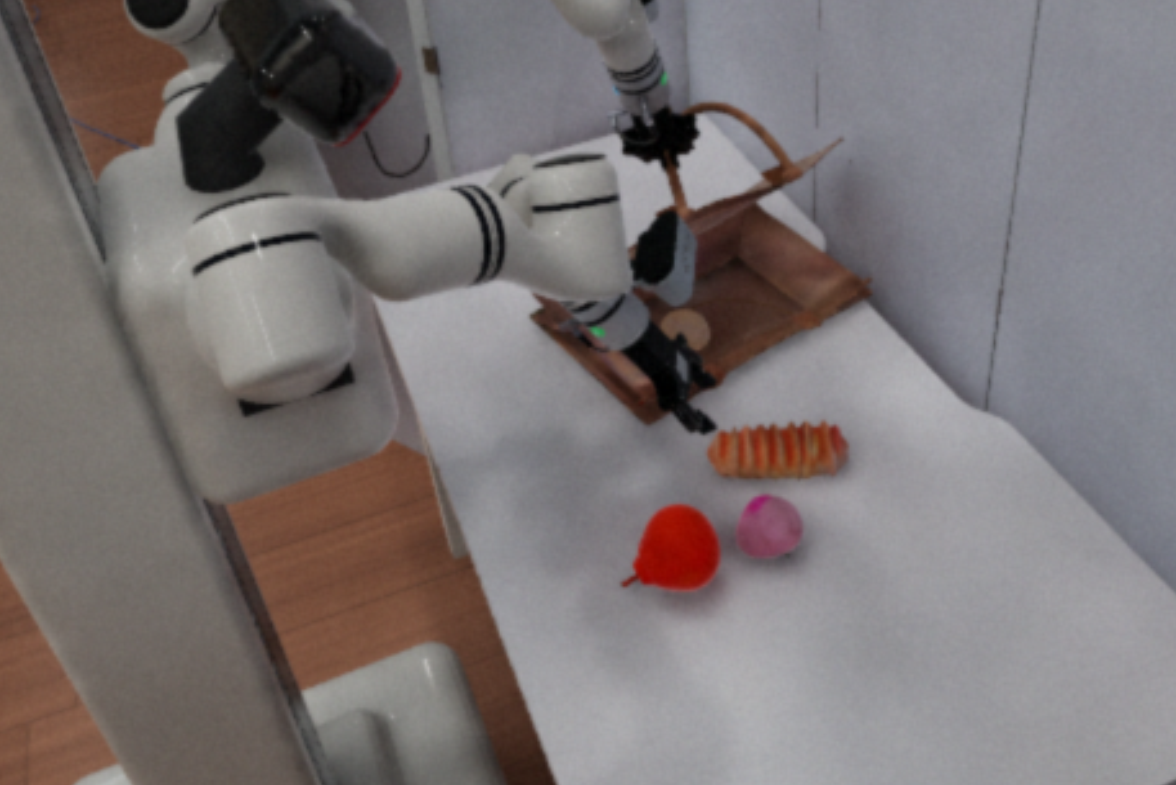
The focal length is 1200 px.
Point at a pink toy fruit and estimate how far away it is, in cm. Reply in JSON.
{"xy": [778, 526], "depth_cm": 118.1}
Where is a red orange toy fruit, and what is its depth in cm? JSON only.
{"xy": [670, 562], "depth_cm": 114.3}
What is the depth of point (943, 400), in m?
1.369
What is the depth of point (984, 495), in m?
1.250
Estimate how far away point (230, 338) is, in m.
0.705
